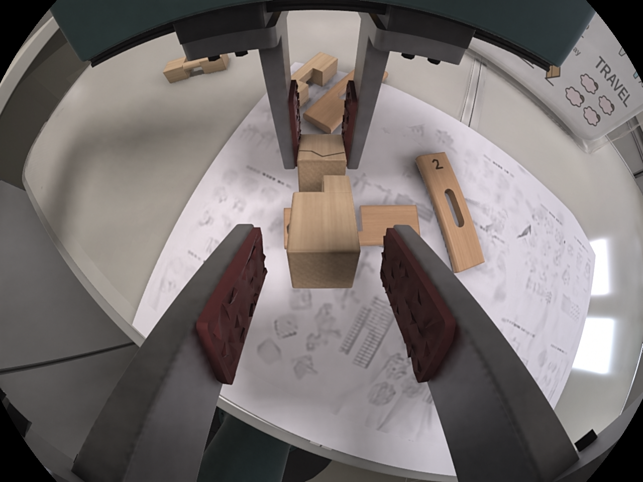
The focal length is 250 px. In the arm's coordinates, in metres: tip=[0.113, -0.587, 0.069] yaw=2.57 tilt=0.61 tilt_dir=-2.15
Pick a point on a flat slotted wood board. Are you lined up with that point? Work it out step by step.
Flat slotted wood board: at (433, 169)
Where the gripper would land if it went straight down: (322, 258)
Error right in the picture ≈ 0.086 m
Error up in the picture ≈ 0.073 m
Picture right, in the arm's axes = (cos(yaw), sin(yaw)) = (cos(2.57), sin(2.57)) = (-0.841, 0.541)
Picture up, in the arm's axes = (-sin(yaw), cos(yaw)) = (-0.541, -0.841)
Move = error right × picture right + error up × picture up = 0.086 × (-0.841, 0.541) + 0.073 × (-0.541, -0.841) = (-0.112, -0.015) m
New position = tip + move = (0.113, -0.587) + (-0.112, -0.015) = (0.001, -0.602) m
Distance to move = √((-0.112)² + (-0.015)²) = 0.113 m
Lined up (within 0.02 m)? 0.113 ≥ 0.02, so no
